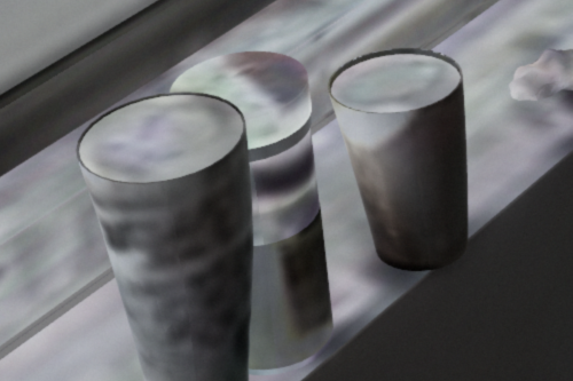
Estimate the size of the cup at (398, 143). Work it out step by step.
Real span: about 11.9 cm
Edges: (393, 48), (406, 269)
Apparent span = sqrt((406 - 393)^2 + (269 - 48)^2) = 221 px
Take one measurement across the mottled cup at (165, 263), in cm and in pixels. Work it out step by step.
Real span: about 6.2 cm
Edges: (112, 268), (253, 255)
Apparent span = sqrt((253 - 112)^2 + (268 - 255)^2) = 142 px
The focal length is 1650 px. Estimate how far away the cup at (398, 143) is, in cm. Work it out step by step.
Depth = focal length * real span / apparent span = 1650 * 11.9 / 221 = 88.8 cm
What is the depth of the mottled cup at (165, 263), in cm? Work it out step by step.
Depth = focal length * real span / apparent span = 1650 * 6.2 / 142 = 72.0 cm
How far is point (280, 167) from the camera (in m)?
0.771
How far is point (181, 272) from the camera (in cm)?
70.7
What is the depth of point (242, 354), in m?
0.760
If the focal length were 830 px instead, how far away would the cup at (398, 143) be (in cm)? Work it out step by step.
Depth = focal length * real span / apparent span = 830 * 11.9 / 221 = 44.7 cm
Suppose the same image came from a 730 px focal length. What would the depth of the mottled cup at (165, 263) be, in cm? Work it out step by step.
Depth = focal length * real span / apparent span = 730 * 6.2 / 142 = 31.9 cm
